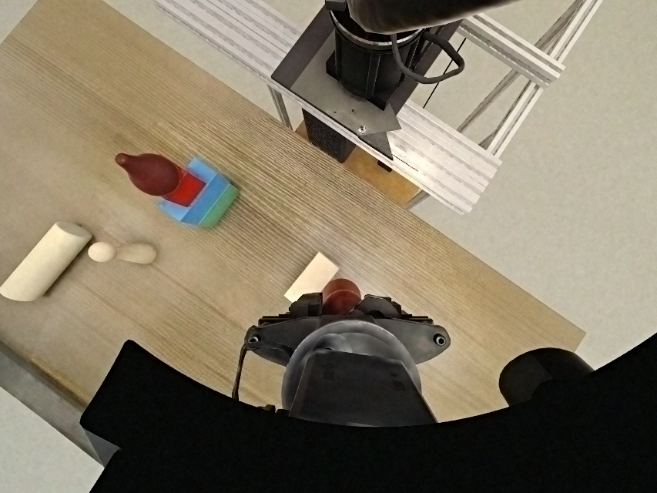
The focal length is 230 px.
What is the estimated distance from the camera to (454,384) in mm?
264

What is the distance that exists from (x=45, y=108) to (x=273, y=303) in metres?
0.37

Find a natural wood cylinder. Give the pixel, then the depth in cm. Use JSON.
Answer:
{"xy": [51, 246], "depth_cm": 26.2}

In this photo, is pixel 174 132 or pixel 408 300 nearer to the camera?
pixel 408 300

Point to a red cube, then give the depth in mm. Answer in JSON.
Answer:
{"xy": [182, 192], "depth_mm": 210}

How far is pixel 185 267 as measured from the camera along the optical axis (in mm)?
285

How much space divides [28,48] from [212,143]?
26.4cm

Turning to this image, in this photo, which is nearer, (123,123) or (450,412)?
(450,412)

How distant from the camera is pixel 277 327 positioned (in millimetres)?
115

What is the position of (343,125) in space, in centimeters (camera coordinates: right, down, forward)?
(2.0, -15.0, 28.5)

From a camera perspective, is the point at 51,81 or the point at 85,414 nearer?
the point at 85,414

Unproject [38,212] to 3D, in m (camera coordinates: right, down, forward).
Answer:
(-0.348, -0.042, 0.296)

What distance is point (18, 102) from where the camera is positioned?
305 millimetres

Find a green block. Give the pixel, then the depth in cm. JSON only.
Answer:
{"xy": [209, 222], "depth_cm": 27.1}

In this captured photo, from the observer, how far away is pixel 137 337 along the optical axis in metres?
0.28

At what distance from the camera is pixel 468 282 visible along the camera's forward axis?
0.27 metres

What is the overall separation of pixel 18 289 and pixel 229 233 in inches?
8.60

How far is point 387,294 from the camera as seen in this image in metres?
0.27

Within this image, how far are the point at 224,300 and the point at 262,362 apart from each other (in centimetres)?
8.5

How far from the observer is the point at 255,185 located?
0.944 ft
